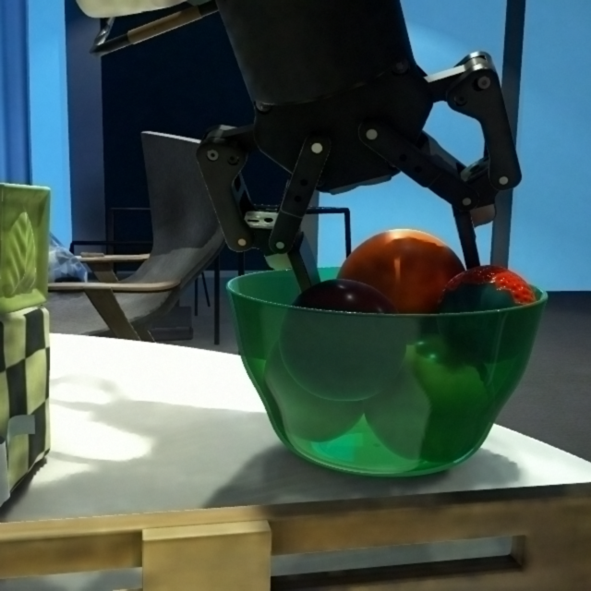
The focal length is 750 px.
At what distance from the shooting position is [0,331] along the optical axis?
28.6 centimetres

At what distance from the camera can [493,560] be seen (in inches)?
8.06

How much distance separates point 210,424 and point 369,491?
116 millimetres

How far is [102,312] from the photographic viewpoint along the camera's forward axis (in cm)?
213.2

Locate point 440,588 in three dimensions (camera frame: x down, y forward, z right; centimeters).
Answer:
(7.6, 19.6, 3.8)

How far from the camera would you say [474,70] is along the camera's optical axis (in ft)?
1.05

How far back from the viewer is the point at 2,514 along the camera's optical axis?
29.8 centimetres

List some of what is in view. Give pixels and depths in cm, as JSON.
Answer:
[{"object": "green bowl", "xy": [309, 390], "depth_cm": 31.1}]

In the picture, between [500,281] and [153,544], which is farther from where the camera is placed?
[500,281]

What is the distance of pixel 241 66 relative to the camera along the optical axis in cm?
32.4

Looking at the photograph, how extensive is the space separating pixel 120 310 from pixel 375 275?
1858mm

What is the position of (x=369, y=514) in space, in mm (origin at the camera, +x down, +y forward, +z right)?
(55, 188, 19)

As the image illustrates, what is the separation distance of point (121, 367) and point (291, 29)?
30.6 cm

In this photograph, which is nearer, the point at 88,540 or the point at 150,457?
the point at 88,540

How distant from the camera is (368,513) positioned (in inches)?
7.40

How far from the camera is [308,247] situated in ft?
1.30

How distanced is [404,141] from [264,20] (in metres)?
0.08

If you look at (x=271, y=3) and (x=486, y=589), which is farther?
(x=271, y=3)
